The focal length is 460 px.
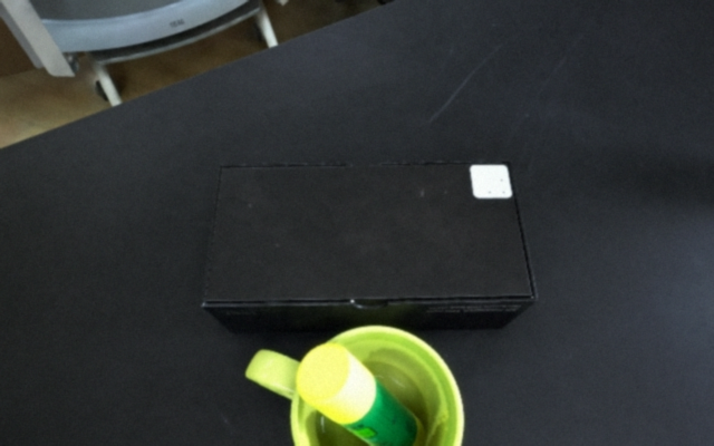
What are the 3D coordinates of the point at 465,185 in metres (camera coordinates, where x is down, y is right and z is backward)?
(-0.025, 0.072, -0.310)

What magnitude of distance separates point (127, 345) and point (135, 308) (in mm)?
27

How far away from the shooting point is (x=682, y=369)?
33.3 centimetres

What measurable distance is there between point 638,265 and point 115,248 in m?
0.415

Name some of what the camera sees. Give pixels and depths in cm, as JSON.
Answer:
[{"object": "glue stick", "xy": [409, 432], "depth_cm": 27.2}, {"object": "black box", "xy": [373, 219], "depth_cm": 29.8}]

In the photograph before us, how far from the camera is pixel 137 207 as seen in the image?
0.386m

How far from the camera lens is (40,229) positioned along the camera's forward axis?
0.377 meters

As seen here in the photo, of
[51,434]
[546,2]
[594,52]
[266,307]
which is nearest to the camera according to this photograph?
[266,307]

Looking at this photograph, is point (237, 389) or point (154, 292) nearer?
point (237, 389)

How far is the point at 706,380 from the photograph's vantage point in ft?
1.082

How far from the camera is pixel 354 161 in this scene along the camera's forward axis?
1.338 ft

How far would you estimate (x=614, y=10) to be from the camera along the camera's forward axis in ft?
1.612

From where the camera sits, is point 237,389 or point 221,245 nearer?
point 221,245

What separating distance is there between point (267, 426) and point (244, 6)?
86.5 cm

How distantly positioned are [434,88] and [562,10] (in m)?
0.179

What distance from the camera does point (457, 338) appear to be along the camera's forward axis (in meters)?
0.342

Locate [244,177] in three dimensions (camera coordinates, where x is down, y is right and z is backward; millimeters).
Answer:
(-30, -75, -311)

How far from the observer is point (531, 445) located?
31.1 centimetres
